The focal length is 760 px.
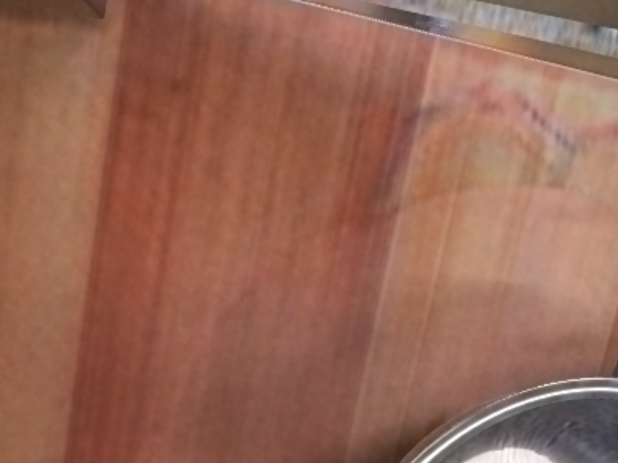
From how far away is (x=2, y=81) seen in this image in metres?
0.139

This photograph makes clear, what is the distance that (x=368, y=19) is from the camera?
0.495ft

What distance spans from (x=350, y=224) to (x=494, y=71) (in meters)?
0.043

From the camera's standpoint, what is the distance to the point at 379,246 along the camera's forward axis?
15.9cm

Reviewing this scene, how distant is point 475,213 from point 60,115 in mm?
85

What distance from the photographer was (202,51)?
0.145 meters

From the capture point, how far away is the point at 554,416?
0.555 ft

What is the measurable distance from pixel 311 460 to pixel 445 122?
3.08 inches

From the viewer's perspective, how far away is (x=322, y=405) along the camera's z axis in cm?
16.2

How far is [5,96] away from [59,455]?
71 mm

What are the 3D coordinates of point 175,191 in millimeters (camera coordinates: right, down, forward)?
(-26, -8, 148)

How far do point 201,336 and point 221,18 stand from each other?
62 millimetres

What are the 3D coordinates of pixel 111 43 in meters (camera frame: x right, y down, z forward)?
(-0.036, -0.034, 0.142)

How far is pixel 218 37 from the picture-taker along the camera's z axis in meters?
0.145

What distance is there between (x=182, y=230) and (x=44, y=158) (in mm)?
28

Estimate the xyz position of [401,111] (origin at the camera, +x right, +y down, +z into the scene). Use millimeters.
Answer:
(19, -24, 155)

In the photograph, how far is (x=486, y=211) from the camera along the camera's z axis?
6.40 inches

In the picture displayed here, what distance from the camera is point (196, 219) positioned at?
150 mm
